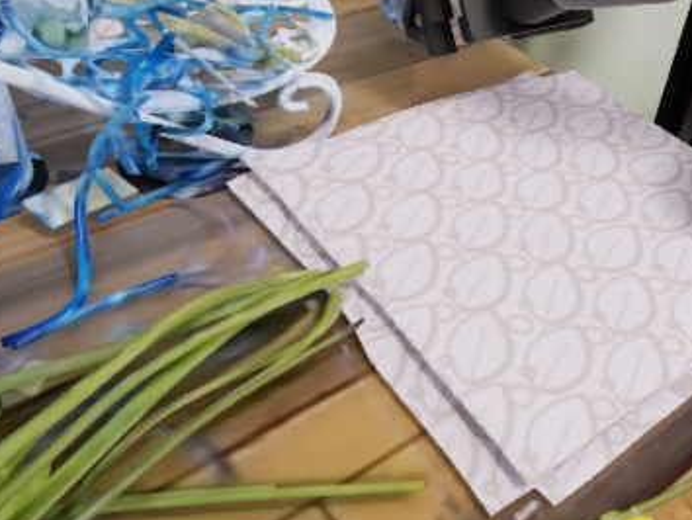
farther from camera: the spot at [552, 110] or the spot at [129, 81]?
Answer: the spot at [552, 110]
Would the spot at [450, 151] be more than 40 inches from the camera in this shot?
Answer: no
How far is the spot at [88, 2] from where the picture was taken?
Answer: approximately 18.6 inches
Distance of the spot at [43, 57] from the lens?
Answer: approximately 17.9 inches
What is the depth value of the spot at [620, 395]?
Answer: approximately 13.9 inches
